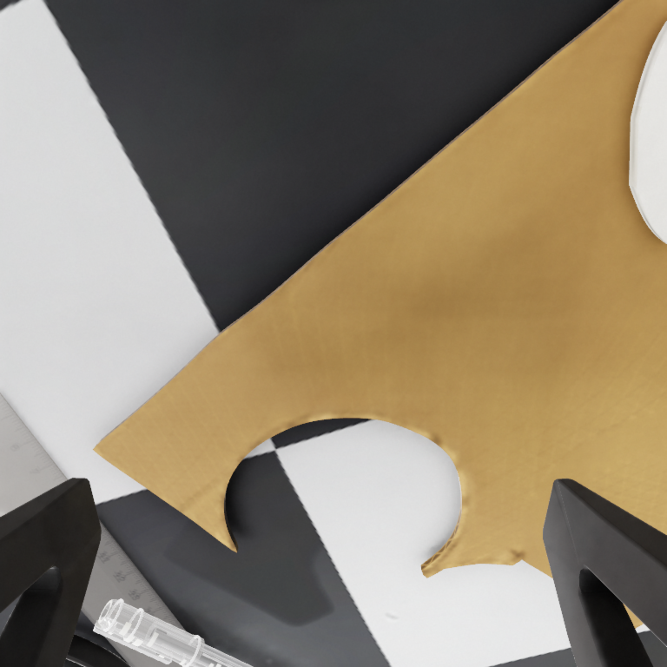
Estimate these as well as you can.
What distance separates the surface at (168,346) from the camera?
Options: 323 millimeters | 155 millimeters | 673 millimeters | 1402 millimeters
155 millimeters

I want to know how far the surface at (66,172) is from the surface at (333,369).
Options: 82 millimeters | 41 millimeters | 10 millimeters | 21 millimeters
82 millimeters

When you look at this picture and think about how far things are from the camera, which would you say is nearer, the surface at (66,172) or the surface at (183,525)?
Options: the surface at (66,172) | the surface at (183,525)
the surface at (66,172)

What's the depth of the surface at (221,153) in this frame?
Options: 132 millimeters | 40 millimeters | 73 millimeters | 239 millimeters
132 millimeters

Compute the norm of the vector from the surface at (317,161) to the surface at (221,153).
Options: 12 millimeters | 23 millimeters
23 millimeters

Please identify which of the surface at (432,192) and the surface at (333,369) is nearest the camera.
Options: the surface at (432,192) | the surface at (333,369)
the surface at (432,192)

